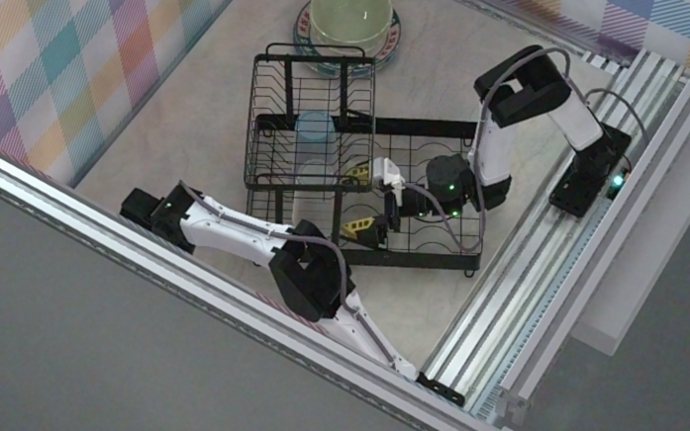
From the lens, the light green bowl @ (351, 7) is about 9.6 ft away.
From where the picture was taken, the black dish rack @ (394, 260) is about 8.5 ft away.
In this image, the depth of the point at (496, 319) is roughly 8.5 ft.
The distance between the camera and the point at (441, 258) comes out to 8.5 ft.
The image puts the point at (50, 69) at a depth of 8.3 ft.
